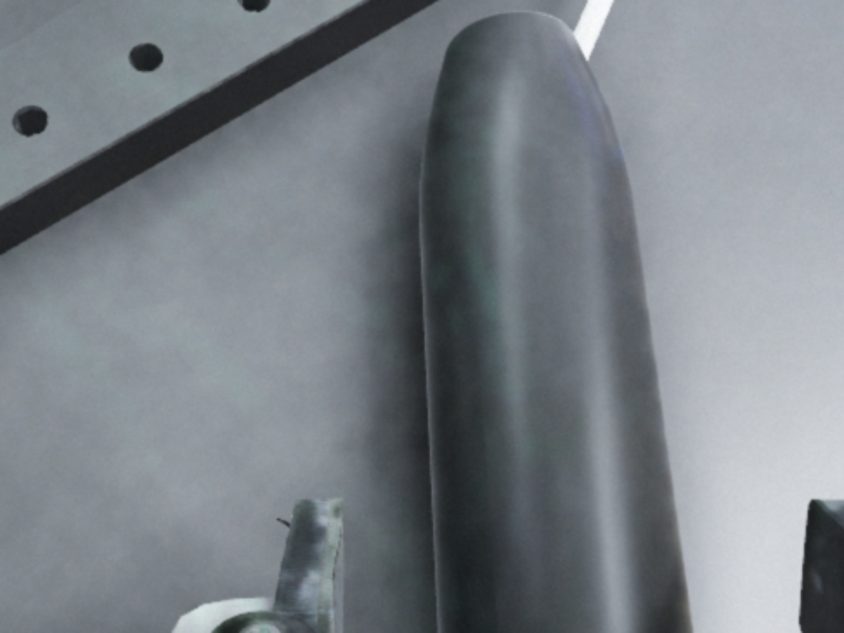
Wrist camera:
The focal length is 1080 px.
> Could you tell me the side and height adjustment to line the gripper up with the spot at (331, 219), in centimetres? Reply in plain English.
3.7 centimeters to the left and 4.1 centimeters up to line up with the spot at (331, 219).
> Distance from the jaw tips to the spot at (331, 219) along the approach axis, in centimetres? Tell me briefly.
Around 6.1 centimeters forward.
